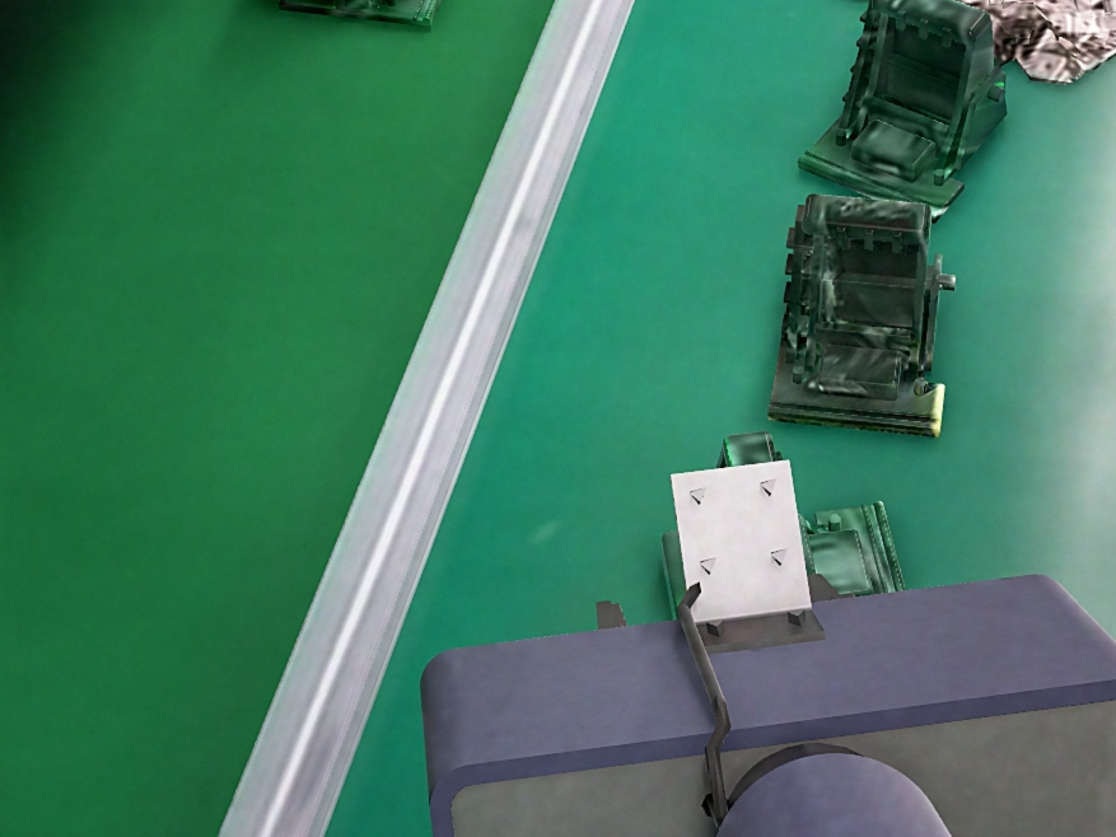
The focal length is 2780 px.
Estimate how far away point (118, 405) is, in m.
0.918
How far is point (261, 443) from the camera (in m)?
0.905
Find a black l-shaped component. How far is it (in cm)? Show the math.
Pixel: (855, 360)
Endpoints: (853, 428), (876, 199)
Apparent span = √((876 - 853)² + (428 - 199)²) = 230 px
Real span ≈ 7.4 cm
Depth = focal length × real span / apparent span = 2780 × 7.4 / 230 = 89.4 cm
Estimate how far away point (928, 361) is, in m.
0.917
